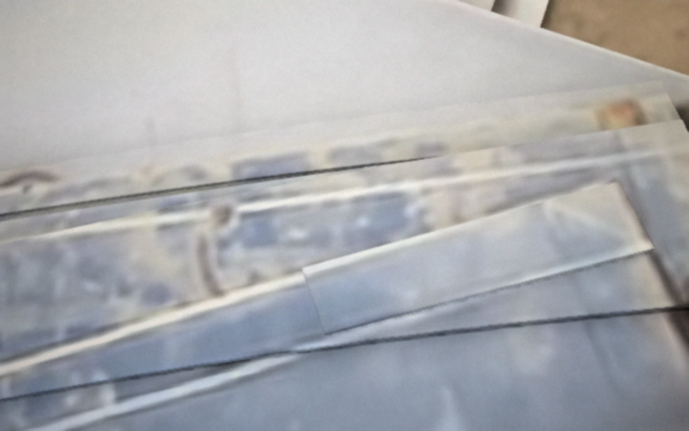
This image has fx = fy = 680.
How far is the spot at pixel [411, 18] from where the picture was taken in cm? No need to be exact.
=> 23 centimeters
Is the distance from the camera to the spot at pixel [543, 33] smaller than the distance from the camera to the spot at pixel [378, 278]?
=> no
what depth is the spot at pixel [255, 203] at
Answer in cm. No need to be exact.
=> 20 centimeters
